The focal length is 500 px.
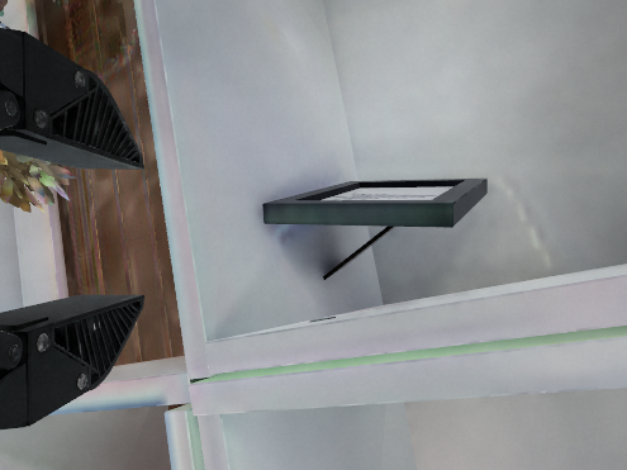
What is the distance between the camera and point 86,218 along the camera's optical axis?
755mm

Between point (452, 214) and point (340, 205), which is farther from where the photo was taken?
point (340, 205)

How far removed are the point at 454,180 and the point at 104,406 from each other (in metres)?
0.291

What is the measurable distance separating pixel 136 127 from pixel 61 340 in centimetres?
63.5

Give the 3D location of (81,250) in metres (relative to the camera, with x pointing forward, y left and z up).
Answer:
(0.757, 0.360, -0.024)

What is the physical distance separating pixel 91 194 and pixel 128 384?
57.0 cm

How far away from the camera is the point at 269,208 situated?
0.305 m

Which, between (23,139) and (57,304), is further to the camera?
(57,304)

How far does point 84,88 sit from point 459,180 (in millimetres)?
304

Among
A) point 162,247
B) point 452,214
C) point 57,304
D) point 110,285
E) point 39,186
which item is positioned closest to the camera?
point 57,304

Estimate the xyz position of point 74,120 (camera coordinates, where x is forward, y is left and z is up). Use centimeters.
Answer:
(14.1, 6.9, 3.3)

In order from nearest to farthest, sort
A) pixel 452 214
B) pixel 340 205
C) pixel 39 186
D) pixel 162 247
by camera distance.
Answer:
pixel 452 214
pixel 340 205
pixel 39 186
pixel 162 247

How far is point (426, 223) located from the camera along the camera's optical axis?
267 millimetres

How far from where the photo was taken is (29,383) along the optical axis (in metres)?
0.119

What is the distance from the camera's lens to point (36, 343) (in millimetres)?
121

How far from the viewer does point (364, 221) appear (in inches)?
11.06

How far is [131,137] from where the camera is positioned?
6.95 inches

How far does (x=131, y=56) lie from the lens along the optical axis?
2.372 ft

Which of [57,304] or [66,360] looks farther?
[57,304]

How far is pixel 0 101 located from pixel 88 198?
2.308 feet

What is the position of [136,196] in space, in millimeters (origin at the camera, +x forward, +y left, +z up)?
(705, 254, 54)

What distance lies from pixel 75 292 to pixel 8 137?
71.9 cm

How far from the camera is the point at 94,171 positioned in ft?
2.463
